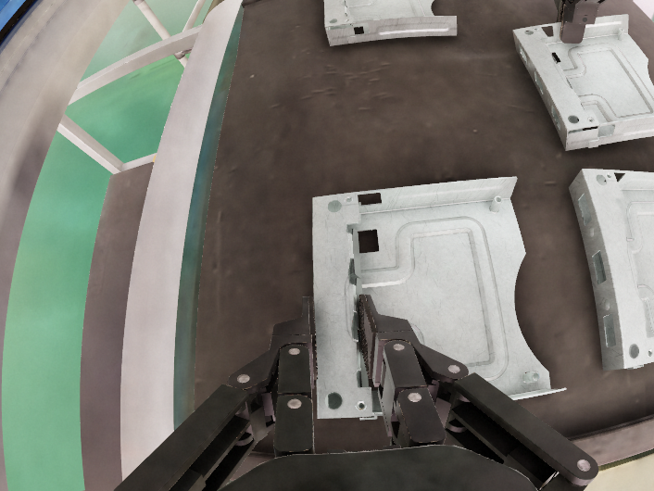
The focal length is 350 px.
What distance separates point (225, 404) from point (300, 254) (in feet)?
0.419

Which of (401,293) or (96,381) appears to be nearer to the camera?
(401,293)

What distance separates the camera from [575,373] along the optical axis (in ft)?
0.470

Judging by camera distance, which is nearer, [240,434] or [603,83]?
[240,434]

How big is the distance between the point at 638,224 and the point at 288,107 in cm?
26.5

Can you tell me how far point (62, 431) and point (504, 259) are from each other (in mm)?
1752

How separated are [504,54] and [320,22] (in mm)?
180

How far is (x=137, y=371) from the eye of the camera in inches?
10.27

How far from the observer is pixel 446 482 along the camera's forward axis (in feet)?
0.186

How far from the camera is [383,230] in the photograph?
19.4 cm

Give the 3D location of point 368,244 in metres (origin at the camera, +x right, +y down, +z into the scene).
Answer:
(0.024, -0.001, 0.198)

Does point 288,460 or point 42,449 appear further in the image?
point 42,449

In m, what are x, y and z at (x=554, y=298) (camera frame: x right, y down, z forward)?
(0.126, 0.027, 0.161)

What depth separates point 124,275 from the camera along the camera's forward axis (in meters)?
0.844

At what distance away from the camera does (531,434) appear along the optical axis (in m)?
0.069

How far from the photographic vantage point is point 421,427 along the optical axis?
3.04 inches

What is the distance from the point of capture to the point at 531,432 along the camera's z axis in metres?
0.070
